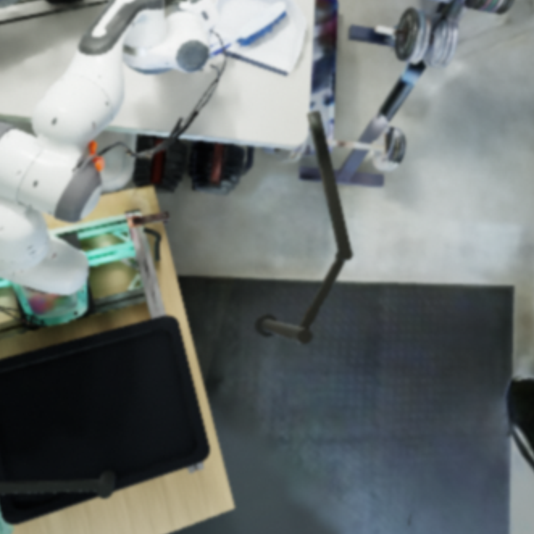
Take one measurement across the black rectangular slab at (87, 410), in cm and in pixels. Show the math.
Physical span ~ 32.1 cm
Edges: (69, 340), (104, 472)
Apparent span = sqrt((104 - 69)**2 + (472 - 340)**2) = 137 px
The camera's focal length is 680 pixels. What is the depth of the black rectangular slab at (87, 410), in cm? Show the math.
Distance from the camera = focal length * physical span / apparent span = 680 * 32.1 / 137 = 159.3 cm
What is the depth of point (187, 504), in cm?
181.5
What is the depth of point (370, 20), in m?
2.896
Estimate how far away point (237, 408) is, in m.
2.592
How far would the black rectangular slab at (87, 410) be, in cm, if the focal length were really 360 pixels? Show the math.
Distance from the camera = focal length * physical span / apparent span = 360 * 32.1 / 137 = 84.4 cm
